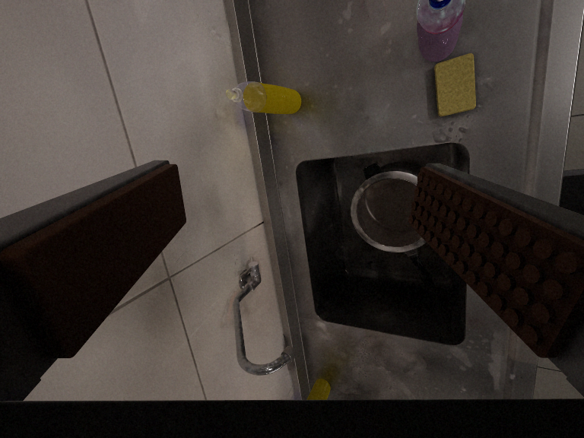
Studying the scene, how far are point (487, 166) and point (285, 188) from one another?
1.525 feet

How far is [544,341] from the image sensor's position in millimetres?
43

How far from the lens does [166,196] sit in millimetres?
75

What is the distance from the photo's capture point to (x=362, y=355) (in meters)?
0.809

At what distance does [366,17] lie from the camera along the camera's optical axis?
1.775ft

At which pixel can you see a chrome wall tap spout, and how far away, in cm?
(254, 369), 40.6 cm

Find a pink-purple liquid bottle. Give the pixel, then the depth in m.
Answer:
(437,30), 0.360 m

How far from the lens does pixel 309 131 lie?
0.668 m

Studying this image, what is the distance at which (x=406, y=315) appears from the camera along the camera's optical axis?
2.622 feet

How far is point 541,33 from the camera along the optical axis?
440mm

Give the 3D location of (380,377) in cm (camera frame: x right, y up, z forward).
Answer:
(26.9, -48.1, 80.4)

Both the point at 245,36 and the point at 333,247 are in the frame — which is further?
the point at 333,247

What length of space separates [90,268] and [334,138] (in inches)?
25.49

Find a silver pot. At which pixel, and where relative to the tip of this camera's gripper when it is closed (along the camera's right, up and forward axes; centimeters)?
(373, 214), offset (29.5, 0.5, 86.2)

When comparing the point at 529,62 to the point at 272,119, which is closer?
the point at 529,62

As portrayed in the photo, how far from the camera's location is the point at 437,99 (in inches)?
20.21

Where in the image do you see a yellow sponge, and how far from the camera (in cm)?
(458, 87), 49.4 cm

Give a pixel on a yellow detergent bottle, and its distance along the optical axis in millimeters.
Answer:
[258, 94], 488 millimeters

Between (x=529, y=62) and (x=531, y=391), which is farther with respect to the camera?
(x=531, y=391)

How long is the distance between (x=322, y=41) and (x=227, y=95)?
0.289 metres

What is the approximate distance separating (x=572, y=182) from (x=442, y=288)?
0.544m

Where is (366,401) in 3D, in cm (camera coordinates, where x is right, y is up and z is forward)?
(0.5, -1.2, 1.7)
